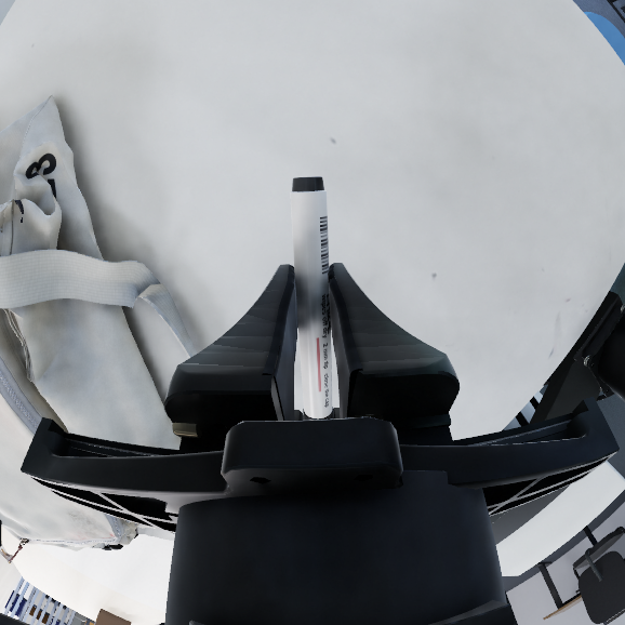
Answer this for the image: point <452, 298> closer to the camera than the white marker at <306, 262>?
Answer:
No.
Answer this for the image: point <222, 183> closer to the camera than point <422, 331>?
Answer:
Yes.
Answer this for the image: point <406, 54> closer to the camera than point <492, 161>?
Answer:
Yes.
What depth does the camera see point <438, 276> at? Give it in cm. Reply in plain English.
Answer:
The estimated depth of point <438, 276> from the camera is 22.9 cm.
Determine whether point <2, 406> is located at a distance greater than 7 cm from the camera.
Answer:
Yes.
Length of the straight line joining point <452, 298> and the white marker at <306, 262>? Give it in cm. Reply in plain English.
Answer:
Straight-line distance, point <452, 298> to the white marker at <306, 262>: 16.9 cm.
Measure the straight-line distance from point <422, 331> to point <222, 183>. Give it in cm. Reply in plain English.
Answer:
Between point <422, 331> and point <222, 183>, the distance is 19.0 cm.
